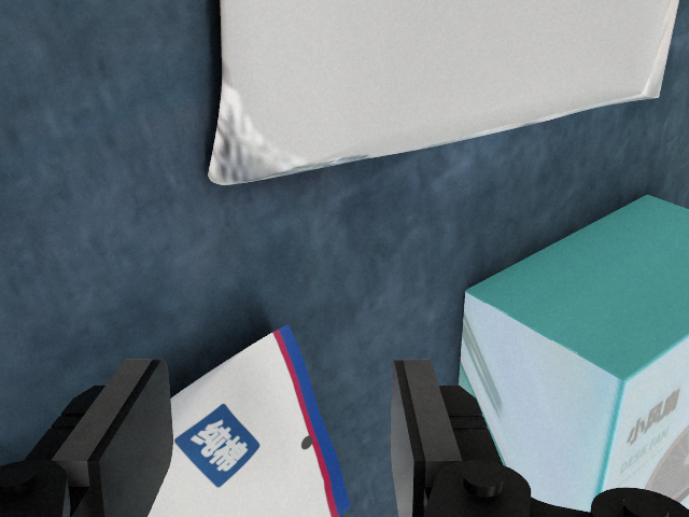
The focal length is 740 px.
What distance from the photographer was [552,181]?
387 mm

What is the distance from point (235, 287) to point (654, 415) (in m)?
0.208

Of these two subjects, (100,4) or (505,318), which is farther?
(505,318)

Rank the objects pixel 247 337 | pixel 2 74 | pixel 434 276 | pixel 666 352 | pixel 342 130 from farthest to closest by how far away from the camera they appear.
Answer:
1. pixel 434 276
2. pixel 666 352
3. pixel 247 337
4. pixel 342 130
5. pixel 2 74

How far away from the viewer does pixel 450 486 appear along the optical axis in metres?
0.093

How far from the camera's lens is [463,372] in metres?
0.397

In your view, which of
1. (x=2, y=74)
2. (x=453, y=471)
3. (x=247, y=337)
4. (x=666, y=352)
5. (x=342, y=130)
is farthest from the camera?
(x=666, y=352)

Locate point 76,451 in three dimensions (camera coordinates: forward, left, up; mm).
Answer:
(102, 37, -27)

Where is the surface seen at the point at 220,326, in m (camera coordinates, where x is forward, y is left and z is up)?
(0.283, 0.048, -0.026)

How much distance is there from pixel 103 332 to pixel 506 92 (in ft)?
0.581

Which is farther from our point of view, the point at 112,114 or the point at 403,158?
the point at 403,158

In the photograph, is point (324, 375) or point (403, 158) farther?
point (324, 375)

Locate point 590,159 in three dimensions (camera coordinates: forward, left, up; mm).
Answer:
(402, -134, 54)

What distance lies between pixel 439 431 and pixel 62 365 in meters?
0.176

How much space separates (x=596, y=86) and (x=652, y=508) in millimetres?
278

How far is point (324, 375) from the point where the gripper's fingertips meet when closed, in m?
0.200

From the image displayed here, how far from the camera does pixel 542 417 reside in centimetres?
35.7

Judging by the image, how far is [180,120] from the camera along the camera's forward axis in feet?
0.782

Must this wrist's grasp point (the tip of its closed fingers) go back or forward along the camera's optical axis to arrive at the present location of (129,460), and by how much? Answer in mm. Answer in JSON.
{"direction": "back", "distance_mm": 20}

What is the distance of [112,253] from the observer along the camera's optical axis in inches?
9.52

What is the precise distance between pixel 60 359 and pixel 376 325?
5.75 inches

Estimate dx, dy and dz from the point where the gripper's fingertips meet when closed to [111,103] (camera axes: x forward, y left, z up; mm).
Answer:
(88, 58, 76)

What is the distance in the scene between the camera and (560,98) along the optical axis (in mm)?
318

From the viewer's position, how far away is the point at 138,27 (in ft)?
0.716

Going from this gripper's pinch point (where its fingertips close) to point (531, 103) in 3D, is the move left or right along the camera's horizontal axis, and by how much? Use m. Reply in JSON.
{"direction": "right", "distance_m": 0.090}

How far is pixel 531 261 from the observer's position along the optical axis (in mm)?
394

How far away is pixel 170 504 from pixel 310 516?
91mm
